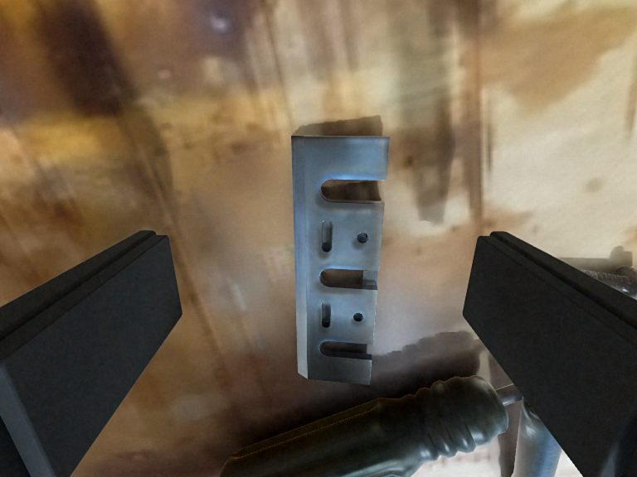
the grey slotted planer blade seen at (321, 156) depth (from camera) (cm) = 8
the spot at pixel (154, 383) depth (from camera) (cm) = 12
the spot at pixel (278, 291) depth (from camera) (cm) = 10
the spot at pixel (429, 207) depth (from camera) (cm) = 9
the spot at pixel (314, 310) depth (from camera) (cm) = 10
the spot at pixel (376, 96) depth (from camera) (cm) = 8
